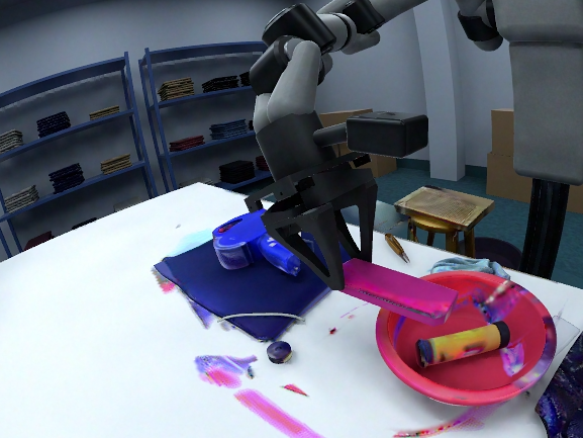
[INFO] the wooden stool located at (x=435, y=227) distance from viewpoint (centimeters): 96.5
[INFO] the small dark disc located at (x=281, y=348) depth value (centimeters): 31.3
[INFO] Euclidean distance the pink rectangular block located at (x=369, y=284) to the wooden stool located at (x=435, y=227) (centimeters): 86.0
